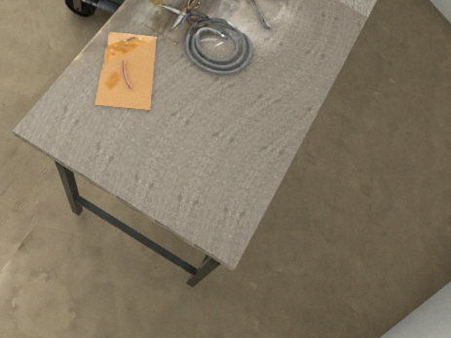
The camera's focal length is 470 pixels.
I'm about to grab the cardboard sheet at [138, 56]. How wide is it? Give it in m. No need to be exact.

0.2 m.

